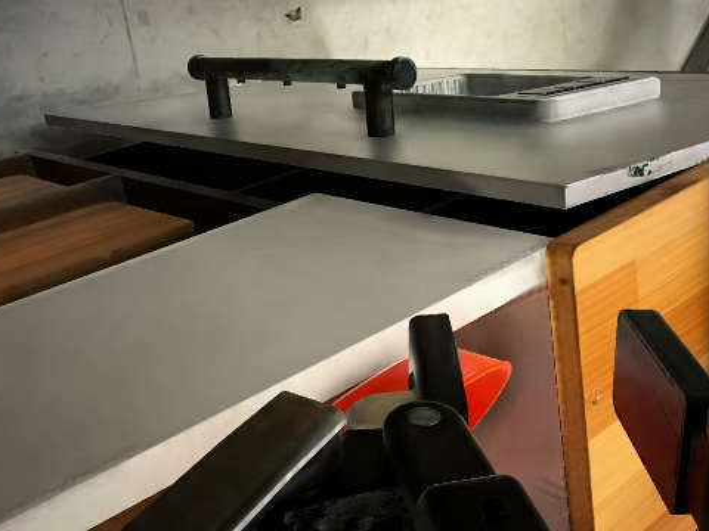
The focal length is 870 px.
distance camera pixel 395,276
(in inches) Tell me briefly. In this image, the depth of pixel 395,276 is roughly 12.0 in.
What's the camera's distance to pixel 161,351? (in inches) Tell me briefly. Pixel 161,351 has a depth from the camera of 10.9 in.
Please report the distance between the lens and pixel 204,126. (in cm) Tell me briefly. The estimated depth of pixel 204,126 from the camera is 54.7 cm.
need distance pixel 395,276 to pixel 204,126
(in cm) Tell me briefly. Pixel 395,276 and pixel 204,126 are 27.9 cm apart.
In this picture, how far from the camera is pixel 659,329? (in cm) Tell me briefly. The depth of pixel 659,329 is 15.4 cm.
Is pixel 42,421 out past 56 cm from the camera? no
